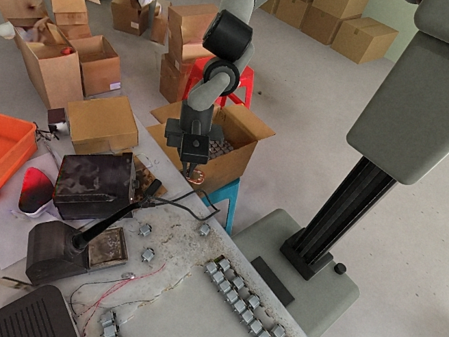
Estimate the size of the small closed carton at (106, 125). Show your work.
True size ≈ 15.6 cm
Edge pixels: (70, 129), (135, 122)
Apparent size = sqrt((135 - 70)^2 + (129 - 122)^2) = 65 px
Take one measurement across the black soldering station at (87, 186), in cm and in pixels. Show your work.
True size ≈ 16.0 cm
Edge pixels: (54, 188), (138, 184)
Apparent size = sqrt((138 - 54)^2 + (188 - 184)^2) = 84 px
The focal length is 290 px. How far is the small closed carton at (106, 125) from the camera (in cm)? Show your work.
Depth = focal length * true size / apparent size = 290 * 15.6 / 65 = 69.6 cm
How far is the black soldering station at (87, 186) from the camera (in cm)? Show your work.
Depth = focal length * true size / apparent size = 290 * 16.0 / 84 = 55.2 cm
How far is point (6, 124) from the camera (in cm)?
69.4
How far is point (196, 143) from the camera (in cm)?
43.3
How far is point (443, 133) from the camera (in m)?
0.527
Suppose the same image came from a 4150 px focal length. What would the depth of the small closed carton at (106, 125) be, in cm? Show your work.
Depth = focal length * true size / apparent size = 4150 * 15.6 / 65 = 996.0 cm
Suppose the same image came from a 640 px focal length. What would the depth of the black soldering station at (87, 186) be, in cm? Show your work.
Depth = focal length * true size / apparent size = 640 * 16.0 / 84 = 121.9 cm
